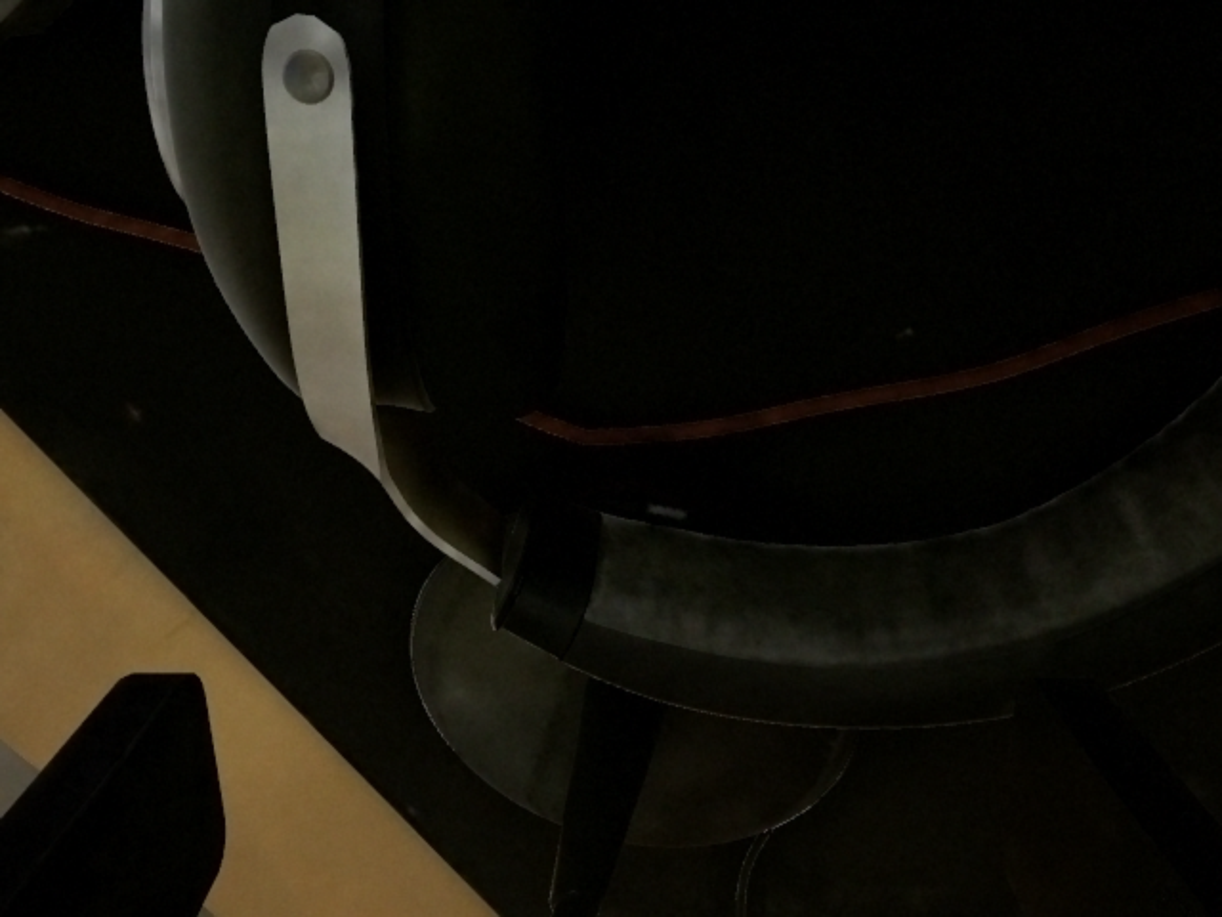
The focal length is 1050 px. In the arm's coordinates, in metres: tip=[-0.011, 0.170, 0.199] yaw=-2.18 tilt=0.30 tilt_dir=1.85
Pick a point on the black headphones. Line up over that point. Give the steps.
Black headphones: at (405, 132)
Going straight down, the gripper lands at: (731, 255)
Offset right in the image ~ -0.032 m
Offset up in the image ~ 0.048 m
Image right, in the arm's axes = (cos(yaw), sin(yaw)) = (cos(-2.18), sin(-2.18)) = (-0.572, -0.820)
Image up, in the arm's axes = (-sin(yaw), cos(yaw)) = (0.820, -0.572)
Move = offset right * image right + offset up * image up = -0.032 * (-0.572, -0.820) + 0.048 * (0.820, -0.572) = (0.058, -0.001) m
Goal = tip + move = (-0.011, 0.170) + (0.058, -0.001) = (0.047, 0.169) m
Distance to move = sqrt(0.058**2 + (-0.001)**2) = 0.058 m
Already lined up (within 0.02 m)? 0.058 >= 0.02, so no
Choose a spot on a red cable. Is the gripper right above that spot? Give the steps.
Red cable: at (587, 438)
Going straight down, the gripper lands at: (731, 255)
Offset right in the image ~ -0.030 m
Offset up in the image ~ -0.046 m
Image right, in the arm's axes = (cos(yaw), sin(yaw)) = (cos(-2.18), sin(-2.18)) = (-0.572, -0.820)
Image up, in the arm's axes = (-sin(yaw), cos(yaw)) = (0.820, -0.572)
Move = offset right * image right + offset up * image up = -0.030 * (-0.572, -0.820) + (-0.046) * (0.820, -0.572) = (-0.021, 0.051) m
Goal = tip + move = (-0.011, 0.170) + (-0.021, 0.051) = (-0.032, 0.221) m
Distance to move = sqrt((-0.021)**2 + 0.051**2) = 0.055 m
Lined up (within 0.02 m)? 0.055 >= 0.02, so no
